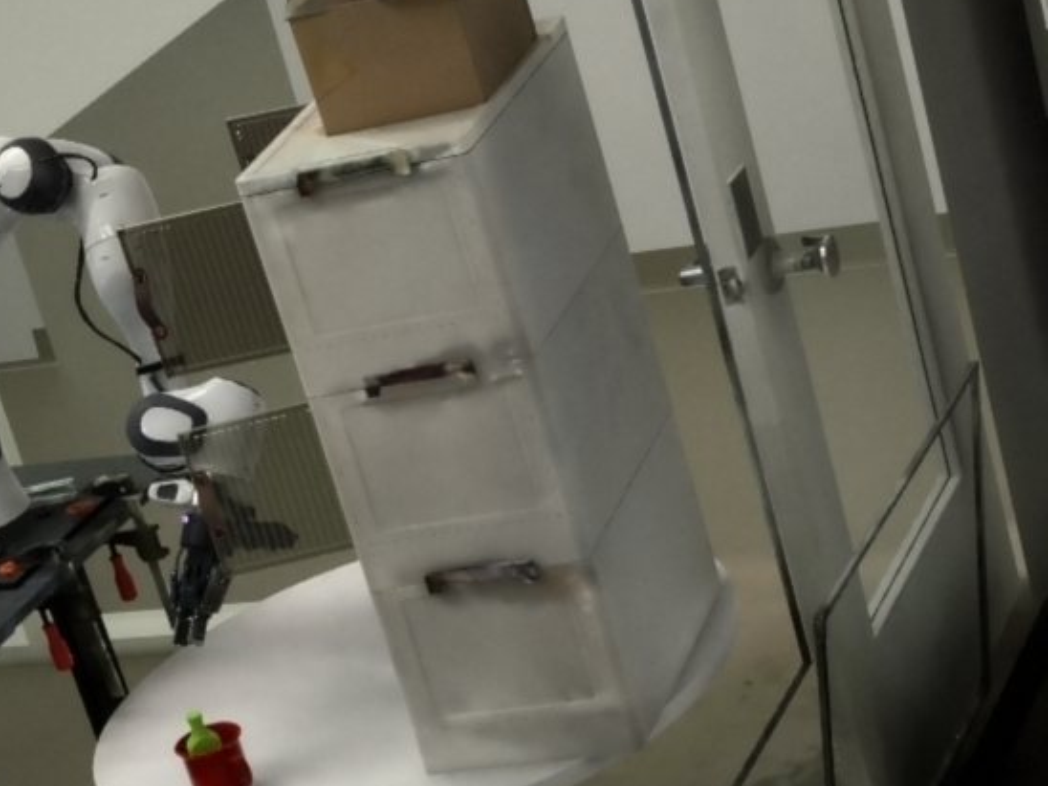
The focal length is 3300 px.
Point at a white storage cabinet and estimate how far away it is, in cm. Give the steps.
Position in the image: (433, 450)
Edges: (350, 160), (520, 764)
Size in the image = sqrt((520 - 350)^2 + (764 - 160)^2) = 627 px
Physical size ≈ 81.1 cm
Depth = focal length * physical size / size in the image = 3300 * 81.1 / 627 = 426.8 cm
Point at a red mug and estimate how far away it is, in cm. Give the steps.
Position in the image: (232, 779)
Edges: (187, 776), (244, 753)
Size in the image = sqrt((244 - 187)^2 + (776 - 753)^2) = 61 px
Physical size ≈ 8.1 cm
Depth = focal length * physical size / size in the image = 3300 * 8.1 / 61 = 438.2 cm
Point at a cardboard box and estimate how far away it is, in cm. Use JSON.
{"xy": [383, 23], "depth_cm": 391.4}
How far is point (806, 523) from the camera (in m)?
4.922
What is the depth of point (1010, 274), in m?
5.614
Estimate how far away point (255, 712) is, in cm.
457.3
